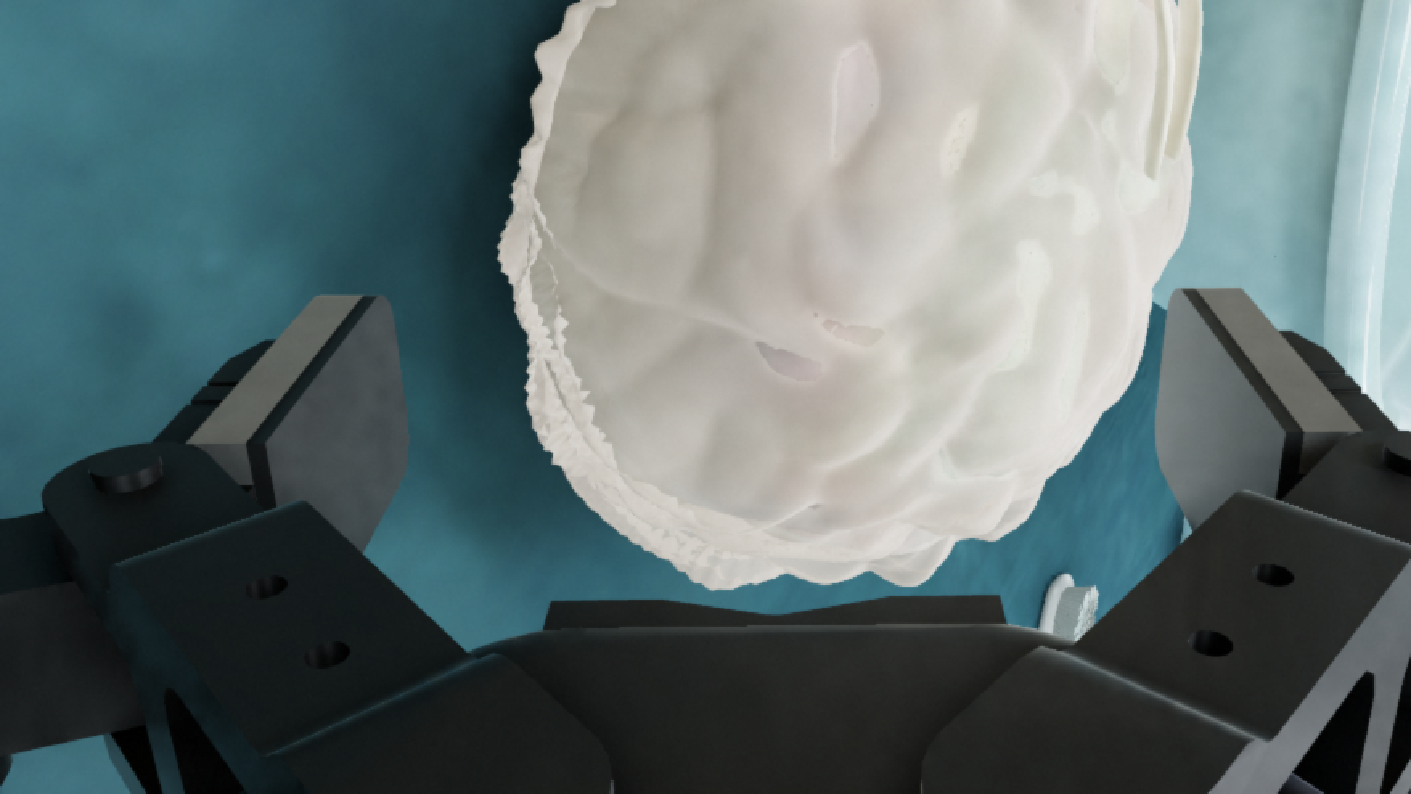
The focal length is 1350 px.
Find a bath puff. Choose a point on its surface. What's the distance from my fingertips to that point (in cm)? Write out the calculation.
Where the fingertips would meet: at (783, 349), depth ≈ 15.7 cm
Bath puff: at (947, 282), depth ≈ 16.0 cm
Ahead = object depth - fingertip depth = 16.0 - 15.7 = 0.3 cm
Right of the fingertips ≈ 1.9 cm
Down from the fingertips ≈ -0.8 cm
Total distance = √(ahead² + right² + down²) = √(0.3² + 1.9² + (-0.8)²) = 2.1 cm
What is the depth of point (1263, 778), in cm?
7.0
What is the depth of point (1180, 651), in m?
0.076
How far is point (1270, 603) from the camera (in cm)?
8.0
